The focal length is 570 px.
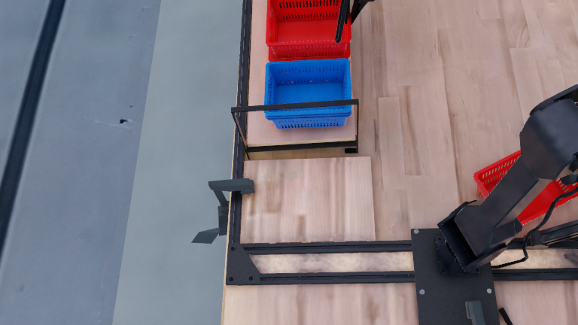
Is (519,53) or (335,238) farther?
(519,53)

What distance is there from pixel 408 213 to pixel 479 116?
0.817 feet

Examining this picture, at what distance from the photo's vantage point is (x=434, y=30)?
1212 millimetres

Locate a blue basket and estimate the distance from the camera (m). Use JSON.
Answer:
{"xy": [296, 91], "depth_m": 1.104}

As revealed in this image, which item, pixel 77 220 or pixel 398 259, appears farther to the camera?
pixel 77 220

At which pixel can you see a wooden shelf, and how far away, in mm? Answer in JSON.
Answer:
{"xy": [260, 138], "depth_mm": 1086}

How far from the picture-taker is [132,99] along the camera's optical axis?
6.985 ft

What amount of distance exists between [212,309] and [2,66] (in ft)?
4.367

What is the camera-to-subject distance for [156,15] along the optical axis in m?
2.304

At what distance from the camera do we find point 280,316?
3.155 feet

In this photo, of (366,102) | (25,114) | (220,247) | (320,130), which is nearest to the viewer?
(320,130)

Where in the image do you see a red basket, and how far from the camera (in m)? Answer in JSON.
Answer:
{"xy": [314, 35], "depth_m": 1.116}

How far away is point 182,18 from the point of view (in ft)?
7.486

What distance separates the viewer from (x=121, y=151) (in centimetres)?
203.3

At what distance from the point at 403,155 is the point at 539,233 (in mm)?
275

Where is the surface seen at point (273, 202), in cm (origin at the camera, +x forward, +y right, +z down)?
(105.6, -2.9, 7.4)

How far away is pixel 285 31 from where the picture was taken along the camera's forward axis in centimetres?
112.7

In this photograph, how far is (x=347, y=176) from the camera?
3.493ft

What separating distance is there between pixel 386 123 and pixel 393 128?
0.058 feet

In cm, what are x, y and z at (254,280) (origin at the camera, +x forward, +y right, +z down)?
(98.6, -6.0, 20.3)
